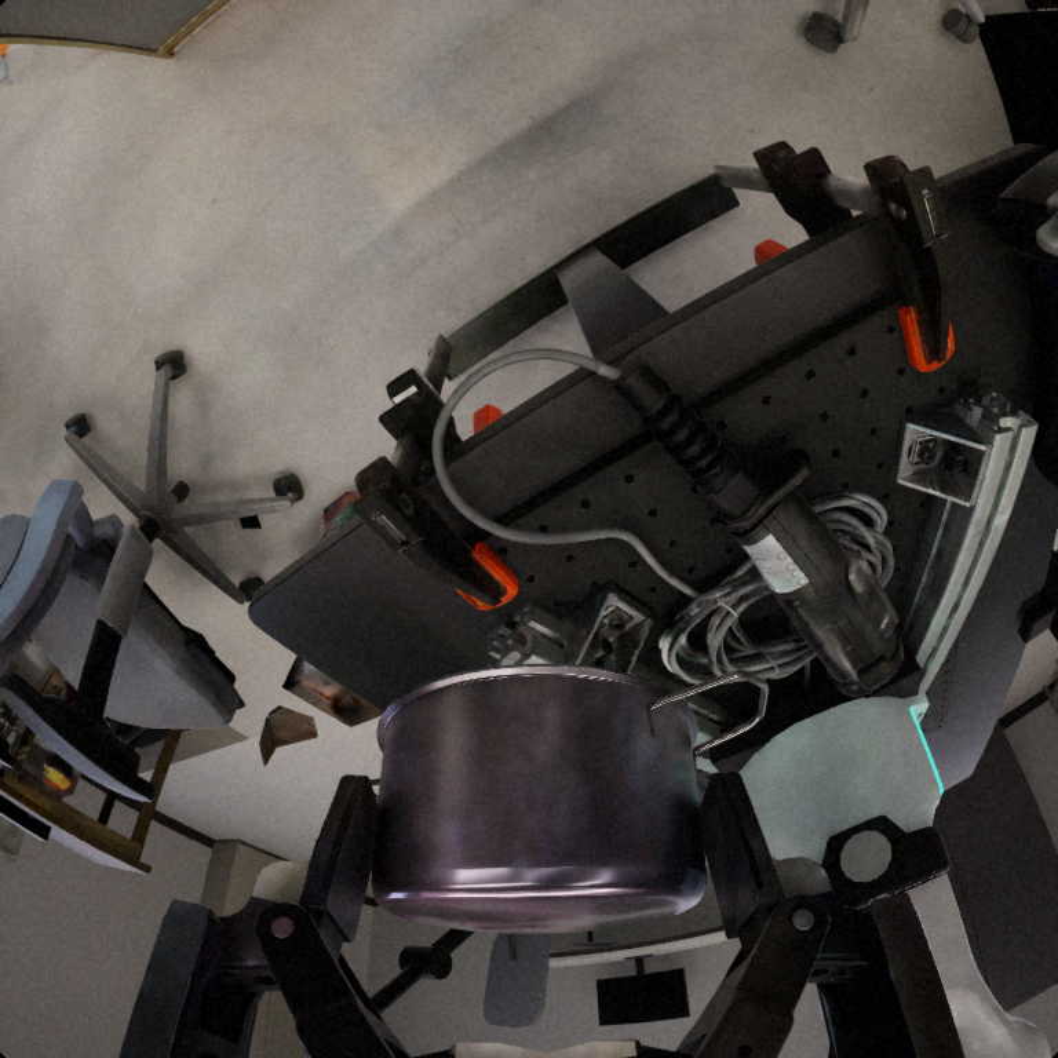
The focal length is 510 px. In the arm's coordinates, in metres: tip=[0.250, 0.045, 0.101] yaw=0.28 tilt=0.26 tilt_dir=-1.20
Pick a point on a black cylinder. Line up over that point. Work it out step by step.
Black cylinder: at (794, 553)
Where the gripper would land: (527, 453)
Offset right in the picture ≈ 0.126 m
Offset up in the picture ≈ -0.023 m
Picture right, in the arm's axes = (cos(yaw), sin(yaw)) = (cos(0.28), sin(0.28)) = (0.961, 0.276)
Picture up, in the arm's axes = (-sin(yaw), cos(yaw)) = (-0.276, 0.961)
Move = offset right × picture right + offset up × picture up = 0.126 × (0.961, 0.276) + (-0.023) × (-0.276, 0.961) = (0.127, 0.013) m
Target = tip + move = (0.250, 0.045) + (0.127, 0.013) = (0.377, 0.058) m
Length of the move = √(0.127² + 0.013²) = 0.128 m
Lined up to begin with (within 0.02 m)? 0.128 ≥ 0.02, so no
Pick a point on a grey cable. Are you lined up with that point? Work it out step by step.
Grey cable: at (675, 641)
Where the gripper would land: (527, 453)
Offset right in the picture ≈ 0.085 m
Offset up in the picture ≈ -0.103 m
Picture right, in the arm's axes = (cos(yaw), sin(yaw)) = (cos(0.28), sin(0.28)) = (0.961, 0.276)
Picture up, in the arm's axes = (-sin(yaw), cos(yaw)) = (-0.276, 0.961)
Move = offset right × picture right + offset up × picture up = 0.085 × (0.961, 0.276) + (-0.103) × (-0.276, 0.961) = (0.110, -0.076) m
Target = tip + move = (0.250, 0.045) + (0.110, -0.076) = (0.360, -0.031) m
Length of the move = √(0.110² + (-0.076)²) = 0.134 m
Lined up (within 0.02 m)? 0.134 ≥ 0.02, so no
